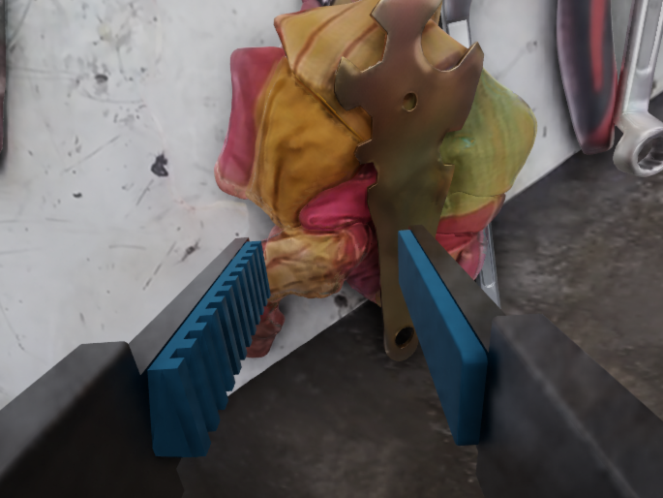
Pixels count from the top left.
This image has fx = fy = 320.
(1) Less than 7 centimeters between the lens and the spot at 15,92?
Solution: no
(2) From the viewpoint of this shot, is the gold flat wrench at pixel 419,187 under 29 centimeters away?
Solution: yes
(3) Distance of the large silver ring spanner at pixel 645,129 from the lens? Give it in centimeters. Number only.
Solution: 12.0
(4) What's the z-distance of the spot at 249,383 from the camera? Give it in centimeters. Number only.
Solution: 20.2
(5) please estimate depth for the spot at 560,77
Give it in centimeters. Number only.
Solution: 14.6
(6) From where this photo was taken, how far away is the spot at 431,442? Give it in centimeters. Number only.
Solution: 20.1
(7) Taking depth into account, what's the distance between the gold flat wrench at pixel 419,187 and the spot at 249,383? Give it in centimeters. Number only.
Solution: 15.5
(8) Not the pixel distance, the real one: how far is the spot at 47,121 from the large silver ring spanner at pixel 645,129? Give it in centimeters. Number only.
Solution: 27.2
